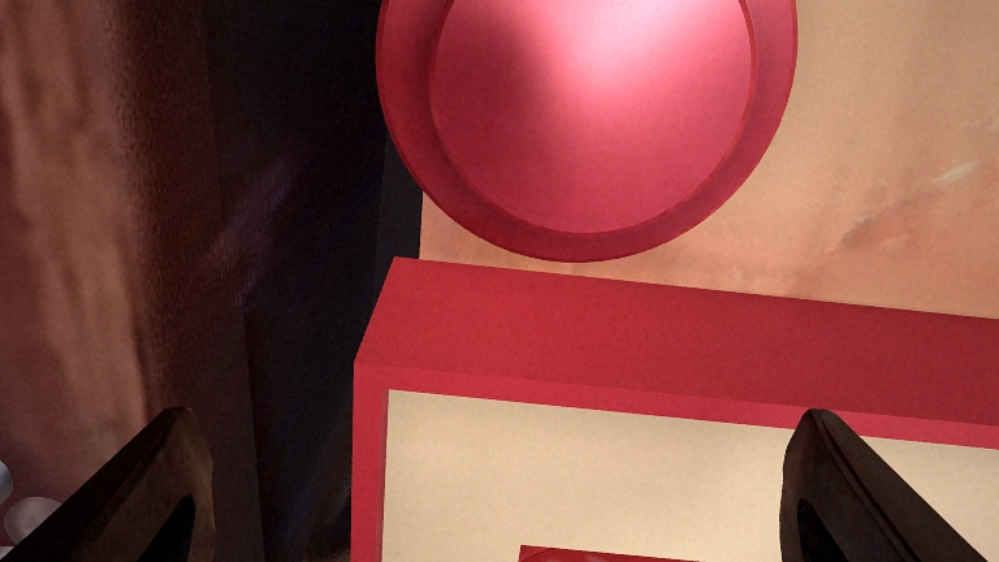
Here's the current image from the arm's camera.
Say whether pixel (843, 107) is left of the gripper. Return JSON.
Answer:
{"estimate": false}
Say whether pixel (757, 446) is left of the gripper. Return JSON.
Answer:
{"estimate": false}
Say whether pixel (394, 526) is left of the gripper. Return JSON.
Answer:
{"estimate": true}
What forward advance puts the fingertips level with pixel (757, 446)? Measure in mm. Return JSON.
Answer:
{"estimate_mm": 38}
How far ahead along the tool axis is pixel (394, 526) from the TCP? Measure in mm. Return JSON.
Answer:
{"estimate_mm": 31}
